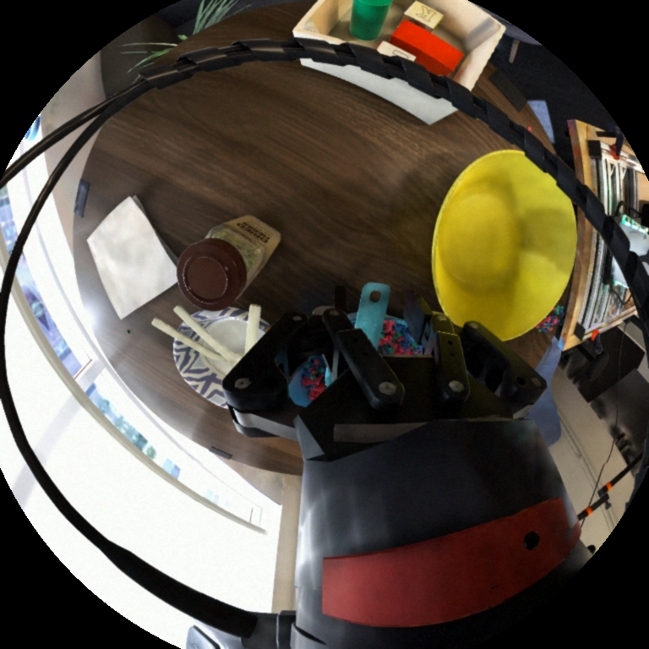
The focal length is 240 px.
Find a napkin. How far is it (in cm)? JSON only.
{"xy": [143, 255], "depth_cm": 21.7}
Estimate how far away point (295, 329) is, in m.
0.11
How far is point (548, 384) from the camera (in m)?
1.20
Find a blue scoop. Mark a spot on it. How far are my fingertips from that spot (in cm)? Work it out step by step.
Where the fingertips would meet: at (374, 300), depth ~ 16.9 cm
Blue scoop: at (368, 320), depth ~ 18.1 cm
Ahead = object depth - fingertip depth = 18.1 - 16.9 = 1.2 cm
Right of the fingertips ~ -0.2 cm
Down from the fingertips ~ 1.4 cm
Straight-line distance = sqrt(ahead**2 + right**2 + down**2) = sqrt(1.2**2 + (-0.2)**2 + 1.4**2) = 1.9 cm
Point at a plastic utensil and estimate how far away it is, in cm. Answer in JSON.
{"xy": [204, 348], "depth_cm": 24.6}
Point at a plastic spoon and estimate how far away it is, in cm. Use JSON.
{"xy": [207, 337], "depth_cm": 23.5}
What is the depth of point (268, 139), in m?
0.17
